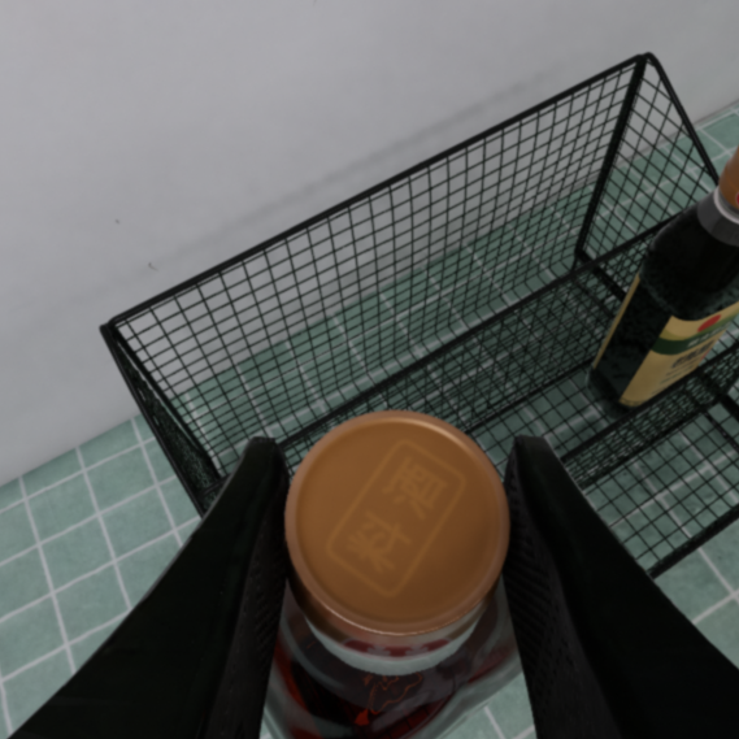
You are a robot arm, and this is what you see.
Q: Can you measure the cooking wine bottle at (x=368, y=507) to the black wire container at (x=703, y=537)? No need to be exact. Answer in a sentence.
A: distance from the cooking wine bottle at (x=368, y=507) to the black wire container at (x=703, y=537) is roughly 35 cm
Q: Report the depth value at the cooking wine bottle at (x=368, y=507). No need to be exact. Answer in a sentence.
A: The cooking wine bottle at (x=368, y=507) lies at roughly 10 cm from the camera.
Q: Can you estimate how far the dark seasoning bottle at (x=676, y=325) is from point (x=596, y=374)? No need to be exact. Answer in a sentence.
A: Point (x=596, y=374) and the dark seasoning bottle at (x=676, y=325) are 12 cm apart.
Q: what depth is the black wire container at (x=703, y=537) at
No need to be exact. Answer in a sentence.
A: The distance between the lens and the black wire container at (x=703, y=537) is 39 cm.
